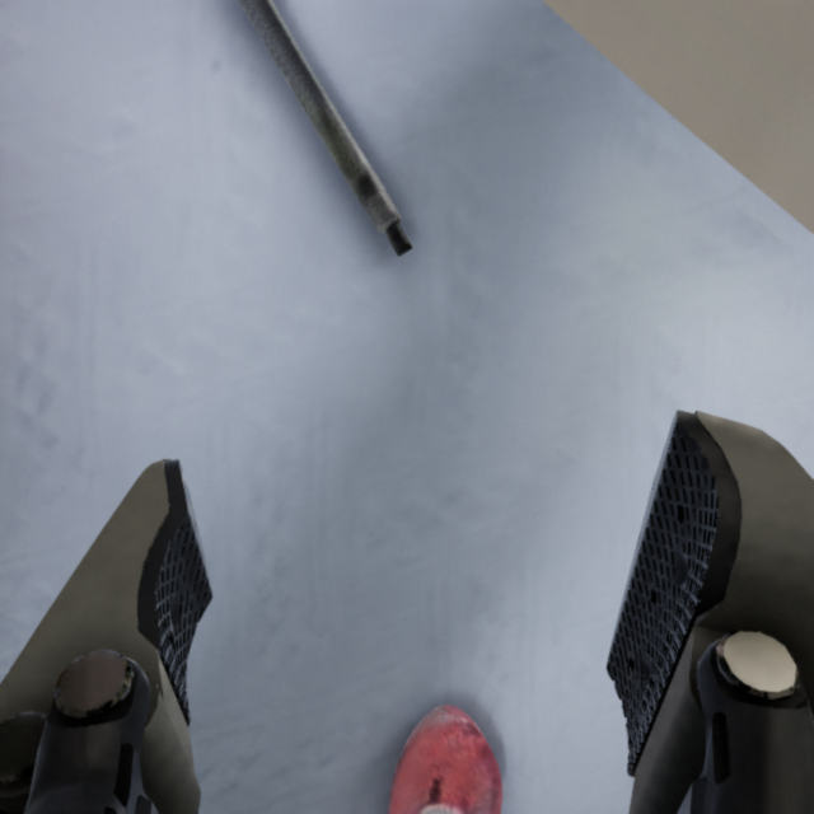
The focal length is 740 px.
- Compared with the jaws, is the pen located at 277,31 on the left or the right? Answer in a sentence.
- In the photo, the pen located at 277,31 is found to the left of the gripper.
- Compared with the jaws, is the spot at pixel 366,195 on the left or the right? Answer in a sentence.
- In the photo, the spot at pixel 366,195 is found to the left of the gripper.
- Compared with the jaws, is the spot at pixel 349,173 on the left or the right? Answer in a sentence.
- In the photo, the spot at pixel 349,173 is found to the left of the gripper.
- Question for the scene: gripper goes 6.8 centimetres ahead in its facing direction — is the pen located at 277,31 still beyond it?
- yes
- Fingertips to the spot at pixel 430,785: how far? No need to be exact. Answer in a sentence.
- The gap between the jaw tips and the spot at pixel 430,785 is about 16 centimetres.
- What forward distance along the gripper's axis separates the fingertips from the spot at pixel 366,195? No need to be exact. Answer in a sentence.
- In the gripper's forward direction, the gap from the tips to the spot at pixel 366,195 measures 14 centimetres.
